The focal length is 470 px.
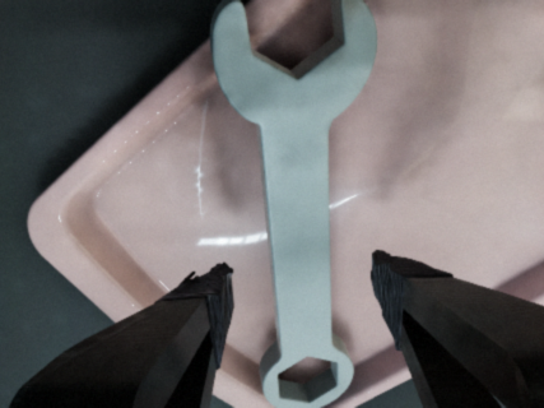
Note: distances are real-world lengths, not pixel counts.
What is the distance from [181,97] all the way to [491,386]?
0.343ft

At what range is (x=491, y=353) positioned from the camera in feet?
0.26

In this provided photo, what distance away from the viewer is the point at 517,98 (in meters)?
0.15

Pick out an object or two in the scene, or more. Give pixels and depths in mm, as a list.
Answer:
- toy wrench (297, 175): 140 mm

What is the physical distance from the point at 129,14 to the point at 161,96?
2.6 cm

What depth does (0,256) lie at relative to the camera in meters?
0.18

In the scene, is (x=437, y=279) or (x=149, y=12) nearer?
(x=437, y=279)

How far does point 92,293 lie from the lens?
0.17 metres

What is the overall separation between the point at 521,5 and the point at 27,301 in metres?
0.20

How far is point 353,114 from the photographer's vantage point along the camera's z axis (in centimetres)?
14.8

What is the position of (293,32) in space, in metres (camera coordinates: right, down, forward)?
(0.006, -0.050, 0.138)

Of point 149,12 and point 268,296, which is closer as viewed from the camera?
point 149,12

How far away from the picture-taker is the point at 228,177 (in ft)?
0.52

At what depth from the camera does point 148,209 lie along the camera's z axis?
0.17m

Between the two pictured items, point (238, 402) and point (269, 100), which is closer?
point (269, 100)

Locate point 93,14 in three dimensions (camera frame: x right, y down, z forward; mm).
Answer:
(-51, -55, 136)

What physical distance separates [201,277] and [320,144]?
51 mm

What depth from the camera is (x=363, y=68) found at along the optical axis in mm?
127
